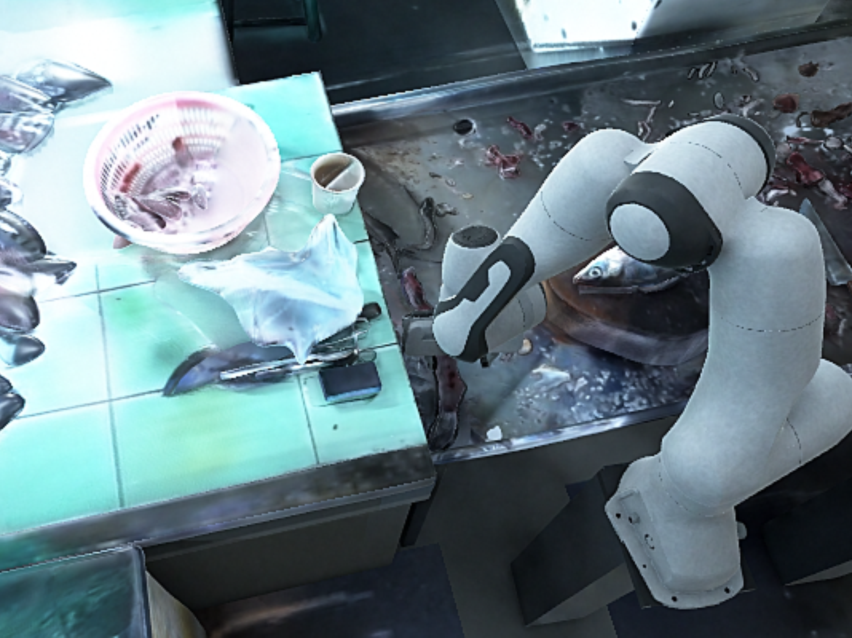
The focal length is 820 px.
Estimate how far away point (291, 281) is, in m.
1.256
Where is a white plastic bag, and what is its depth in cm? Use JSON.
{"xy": [262, 295], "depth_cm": 125.1}
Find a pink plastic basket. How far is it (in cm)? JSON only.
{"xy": [209, 133], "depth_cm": 149.8}
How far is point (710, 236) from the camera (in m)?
0.824
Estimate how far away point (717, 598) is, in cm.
119.6
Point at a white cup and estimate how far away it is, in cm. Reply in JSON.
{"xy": [339, 184], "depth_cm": 145.9}
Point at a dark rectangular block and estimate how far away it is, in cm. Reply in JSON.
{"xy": [350, 383], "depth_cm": 126.1}
